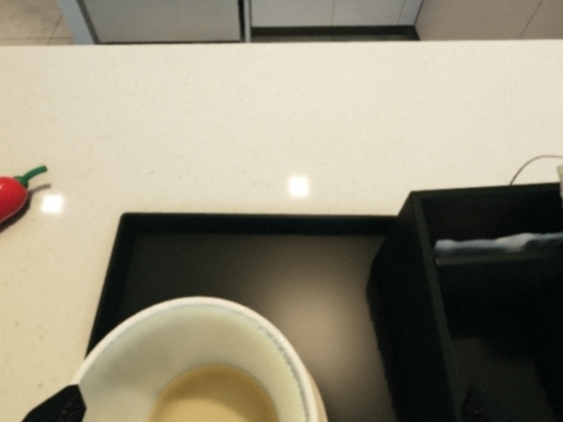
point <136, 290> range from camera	0.258 m
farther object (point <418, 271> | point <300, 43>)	Point <300, 43>
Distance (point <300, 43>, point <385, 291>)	0.277 m
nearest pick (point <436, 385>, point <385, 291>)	Point <436, 385>
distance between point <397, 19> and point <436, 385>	1.680 m
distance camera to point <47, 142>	0.326 m
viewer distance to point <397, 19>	1.579 m
